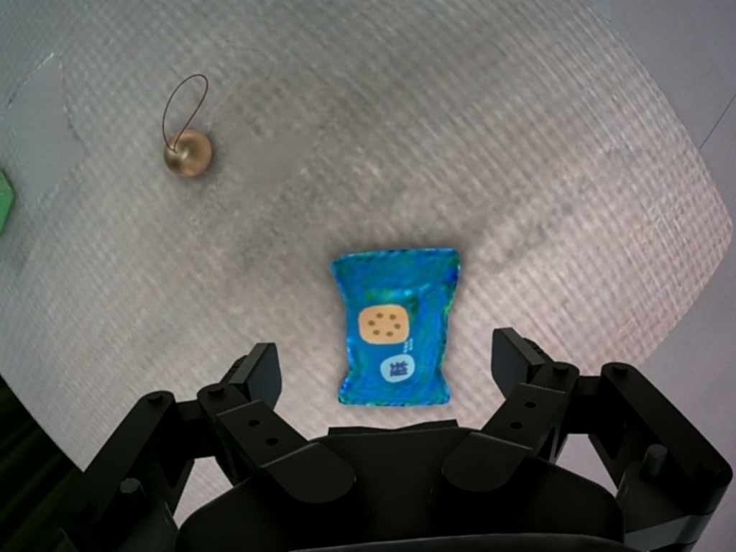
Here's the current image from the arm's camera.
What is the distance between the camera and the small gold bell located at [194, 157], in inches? 8.0 inches
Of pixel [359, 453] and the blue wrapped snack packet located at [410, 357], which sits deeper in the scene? The blue wrapped snack packet located at [410, 357]
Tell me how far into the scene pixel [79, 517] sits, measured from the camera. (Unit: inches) 1.9 inches
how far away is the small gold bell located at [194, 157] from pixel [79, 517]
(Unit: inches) 7.9 inches
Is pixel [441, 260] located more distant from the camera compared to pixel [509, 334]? Yes
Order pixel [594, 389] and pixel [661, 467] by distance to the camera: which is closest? Pixel [661, 467]
